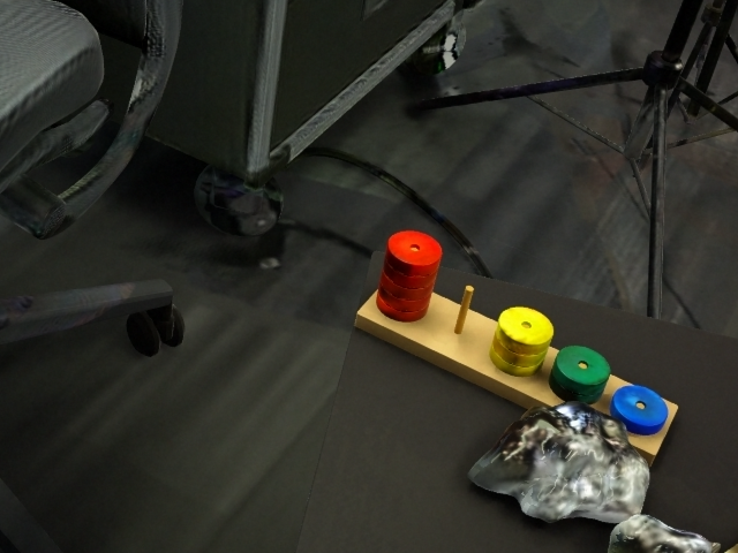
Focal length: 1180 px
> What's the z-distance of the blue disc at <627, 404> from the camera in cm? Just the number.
74.8
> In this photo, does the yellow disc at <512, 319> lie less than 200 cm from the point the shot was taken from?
yes
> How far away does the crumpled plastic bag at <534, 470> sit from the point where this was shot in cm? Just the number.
68.8
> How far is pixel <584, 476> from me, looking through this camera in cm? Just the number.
68.6
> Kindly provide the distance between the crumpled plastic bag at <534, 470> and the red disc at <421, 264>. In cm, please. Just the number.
15.4
